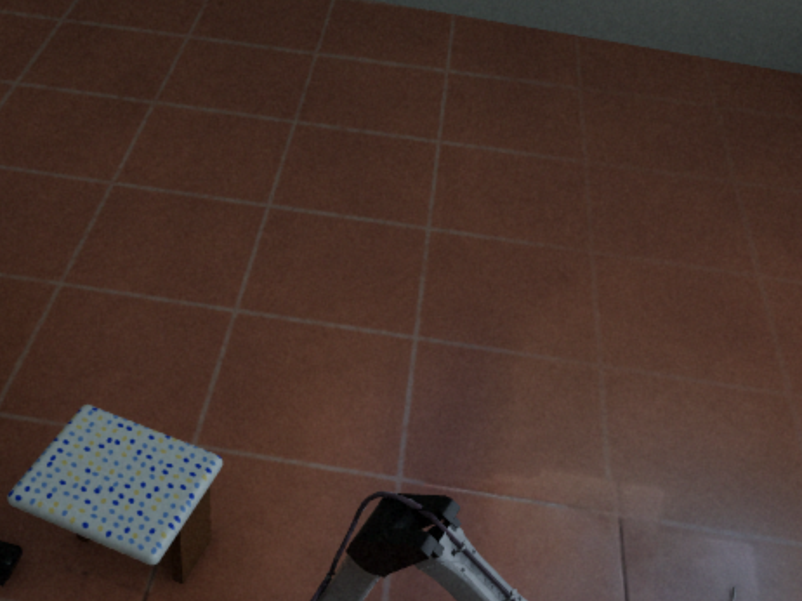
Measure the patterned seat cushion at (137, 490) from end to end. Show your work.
Actual size: about 25.6 cm
Endpoints: (45, 450), (190, 513)
Size in the image = sqrt((190 - 45)^2 + (513 - 450)^2) = 158 px
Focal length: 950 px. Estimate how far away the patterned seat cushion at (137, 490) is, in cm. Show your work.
Depth = focal length * actual size / size in the image = 950 * 25.6 / 158 = 153.9 cm
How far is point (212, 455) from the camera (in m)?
1.501
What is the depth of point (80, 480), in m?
1.455
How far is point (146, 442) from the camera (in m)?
1.512
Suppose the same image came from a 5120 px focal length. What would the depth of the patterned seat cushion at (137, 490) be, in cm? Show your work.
Depth = focal length * actual size / size in the image = 5120 * 25.6 / 158 = 829.6 cm
